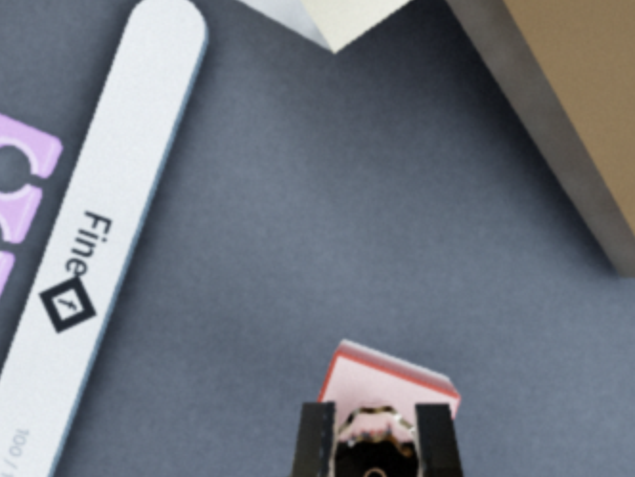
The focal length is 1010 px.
camera-to-white nail file located at [111, 186] distance: 0.297 meters
pixel [215, 309] depth (from camera): 0.302 meters
pixel [565, 217] distance to camera: 0.297 meters
